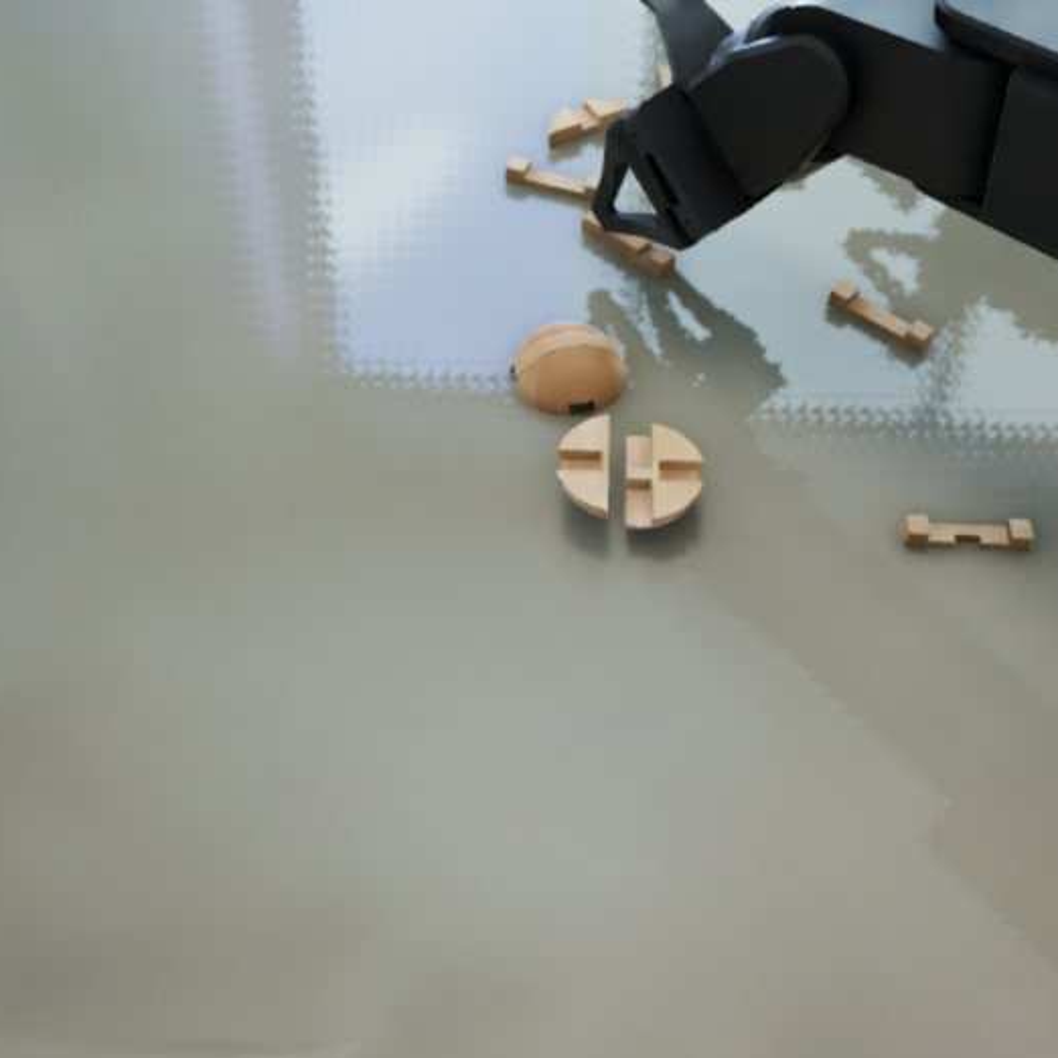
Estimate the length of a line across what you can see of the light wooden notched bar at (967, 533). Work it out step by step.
Actual size ≈ 5.9 cm
Edge pixels: (900, 531), (1033, 536)
Apparent size = sqrt((1033 - 900)^2 + (536 - 531)^2) = 133 px
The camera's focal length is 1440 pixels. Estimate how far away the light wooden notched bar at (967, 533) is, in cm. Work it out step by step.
Distance = focal length * actual size / apparent size = 1440 * 5.9 / 133 = 63.9 cm
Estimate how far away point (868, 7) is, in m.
0.565
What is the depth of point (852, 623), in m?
0.627
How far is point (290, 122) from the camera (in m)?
0.828
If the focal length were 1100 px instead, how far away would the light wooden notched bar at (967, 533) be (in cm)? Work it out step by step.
Distance = focal length * actual size / apparent size = 1100 * 5.9 / 133 = 48.8 cm
